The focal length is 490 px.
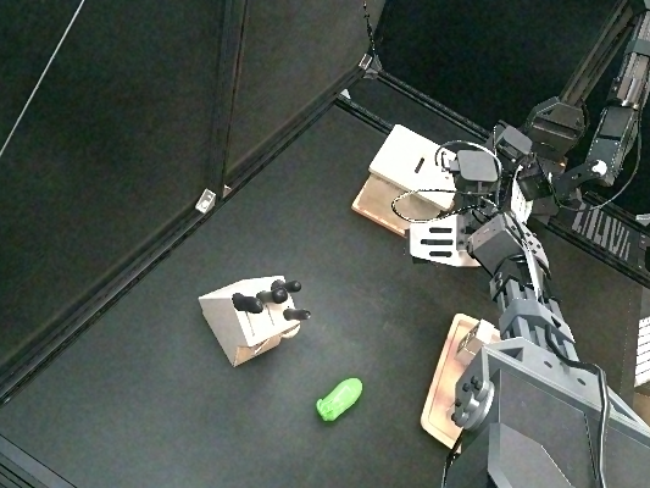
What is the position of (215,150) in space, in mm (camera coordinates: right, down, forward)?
(-158, -135, 712)

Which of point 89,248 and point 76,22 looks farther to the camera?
point 89,248

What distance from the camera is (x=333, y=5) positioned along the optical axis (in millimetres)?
819

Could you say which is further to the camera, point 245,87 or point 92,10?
point 245,87

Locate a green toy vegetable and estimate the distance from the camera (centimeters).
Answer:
(326, 409), 62.3 centimeters

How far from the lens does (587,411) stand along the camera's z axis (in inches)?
9.59

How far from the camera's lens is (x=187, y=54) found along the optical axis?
538 mm

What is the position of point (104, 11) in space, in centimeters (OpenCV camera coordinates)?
(-18.1, -19.0, 40.7)

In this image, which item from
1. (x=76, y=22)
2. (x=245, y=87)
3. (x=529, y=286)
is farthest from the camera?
(x=245, y=87)

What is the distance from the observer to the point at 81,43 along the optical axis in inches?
15.92

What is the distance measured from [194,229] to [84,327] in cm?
21.4

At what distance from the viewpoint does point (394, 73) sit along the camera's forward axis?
3.853ft

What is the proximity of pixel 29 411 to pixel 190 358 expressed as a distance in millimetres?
183

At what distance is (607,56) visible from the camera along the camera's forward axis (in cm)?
82.1

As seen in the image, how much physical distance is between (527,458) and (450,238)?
17.16 inches

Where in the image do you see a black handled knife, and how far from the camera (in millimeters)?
[276, 294], 535 millimeters

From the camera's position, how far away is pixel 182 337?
66.3cm

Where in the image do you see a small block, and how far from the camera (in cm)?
[476,337], 69.2 cm

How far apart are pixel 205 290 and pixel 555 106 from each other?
698 millimetres

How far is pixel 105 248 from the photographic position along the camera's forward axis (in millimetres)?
614
